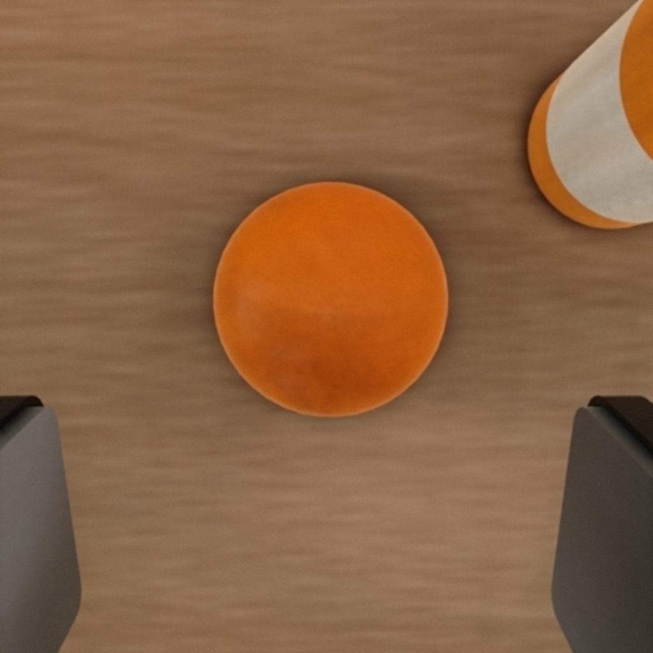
breadth of the toy orange (cm)	4.6
